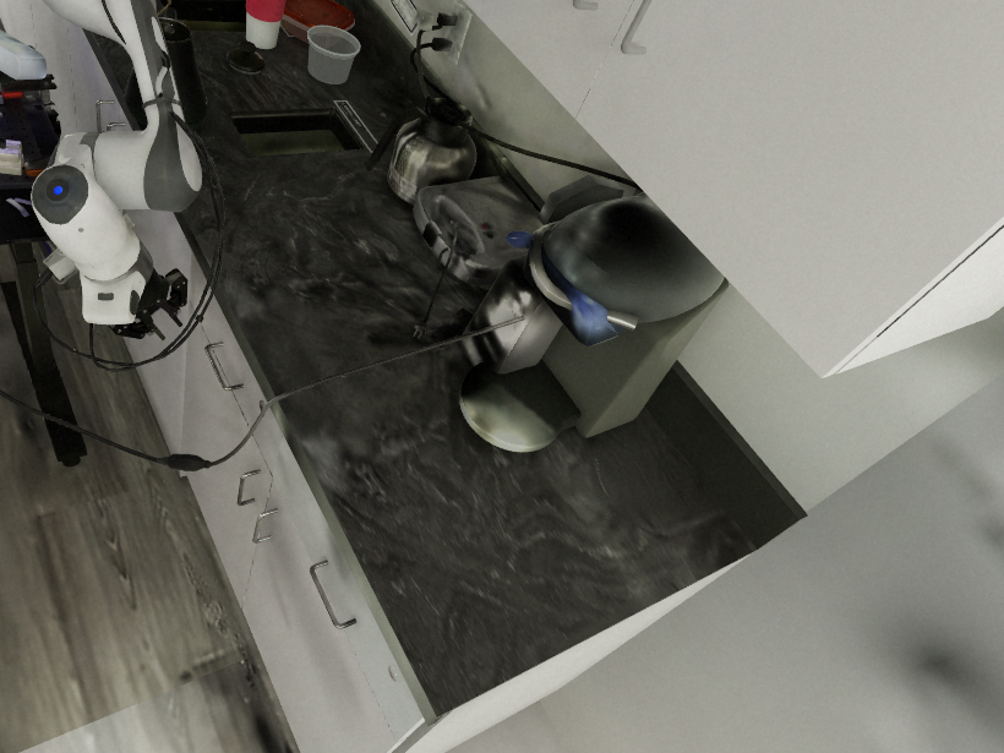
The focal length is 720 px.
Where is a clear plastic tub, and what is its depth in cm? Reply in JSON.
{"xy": [323, 52], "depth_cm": 153.1}
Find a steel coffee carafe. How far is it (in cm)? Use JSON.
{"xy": [435, 143], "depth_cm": 132.4}
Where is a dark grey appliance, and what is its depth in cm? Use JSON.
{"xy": [614, 261], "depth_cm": 92.6}
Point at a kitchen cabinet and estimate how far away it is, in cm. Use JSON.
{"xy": [305, 631], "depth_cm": 124.2}
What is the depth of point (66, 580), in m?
1.656
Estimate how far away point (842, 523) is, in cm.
101.6
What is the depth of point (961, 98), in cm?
51.7
